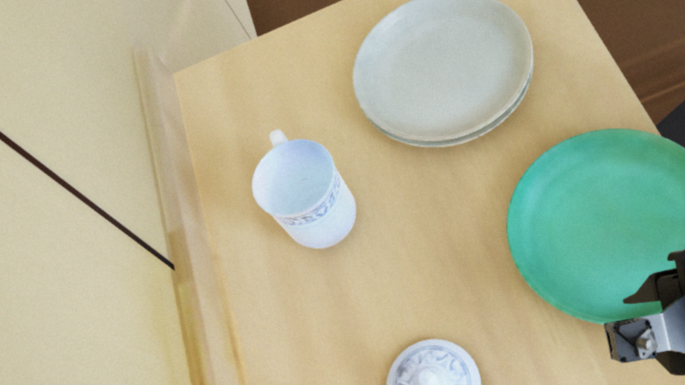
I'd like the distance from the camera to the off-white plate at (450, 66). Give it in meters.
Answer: 0.870
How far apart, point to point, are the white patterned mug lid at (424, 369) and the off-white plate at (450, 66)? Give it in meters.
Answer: 0.345
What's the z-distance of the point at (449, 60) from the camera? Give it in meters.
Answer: 0.874
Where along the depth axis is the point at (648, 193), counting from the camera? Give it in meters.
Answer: 0.746
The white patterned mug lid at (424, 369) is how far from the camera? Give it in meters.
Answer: 0.700
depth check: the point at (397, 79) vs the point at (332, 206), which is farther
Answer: point at (397, 79)
